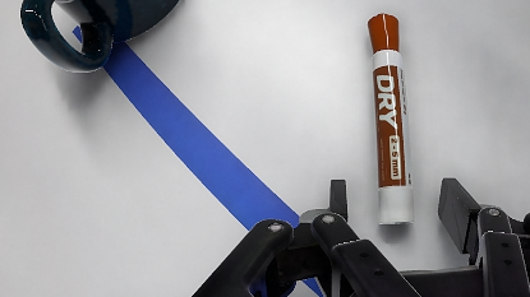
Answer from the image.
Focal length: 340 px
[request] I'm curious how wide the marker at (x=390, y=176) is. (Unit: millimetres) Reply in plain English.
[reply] A gripper closing on the marker at (x=390, y=176) needs an opening of about 17mm.
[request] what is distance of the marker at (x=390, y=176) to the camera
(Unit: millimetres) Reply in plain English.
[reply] The camera sees the marker at (x=390, y=176) at a depth of 159mm.
